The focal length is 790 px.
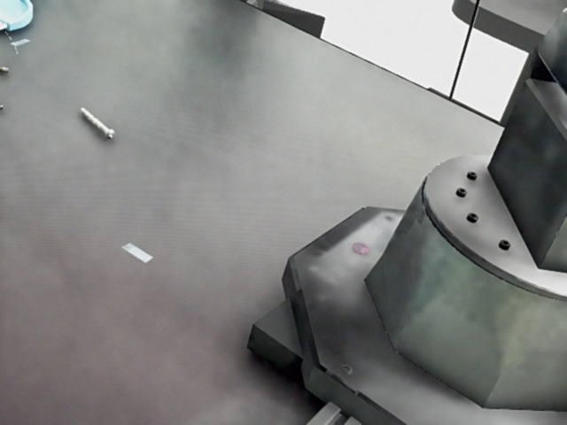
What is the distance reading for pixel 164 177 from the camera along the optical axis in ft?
1.83

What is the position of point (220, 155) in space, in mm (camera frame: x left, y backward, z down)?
(48, -599, -43)

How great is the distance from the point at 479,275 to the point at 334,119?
0.34 m

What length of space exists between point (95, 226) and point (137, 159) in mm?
87

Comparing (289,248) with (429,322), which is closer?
(429,322)

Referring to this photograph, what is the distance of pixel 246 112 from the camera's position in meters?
0.67

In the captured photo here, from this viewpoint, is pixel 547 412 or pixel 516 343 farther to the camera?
pixel 547 412

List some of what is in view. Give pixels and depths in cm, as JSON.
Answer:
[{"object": "silver screw", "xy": [110, 135], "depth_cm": 57.9}]

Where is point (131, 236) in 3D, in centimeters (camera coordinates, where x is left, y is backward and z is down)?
(9.5, -49.5, 1.5)

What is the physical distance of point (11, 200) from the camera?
1.633 feet

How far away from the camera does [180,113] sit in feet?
2.09

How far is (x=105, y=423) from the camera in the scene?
375 millimetres

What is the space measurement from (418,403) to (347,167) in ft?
0.90

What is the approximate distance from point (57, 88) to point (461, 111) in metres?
0.38

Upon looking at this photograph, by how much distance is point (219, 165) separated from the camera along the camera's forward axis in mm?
587

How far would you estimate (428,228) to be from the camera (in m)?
0.39

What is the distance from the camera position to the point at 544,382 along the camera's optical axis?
38.8 cm

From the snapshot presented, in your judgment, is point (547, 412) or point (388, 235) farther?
point (388, 235)
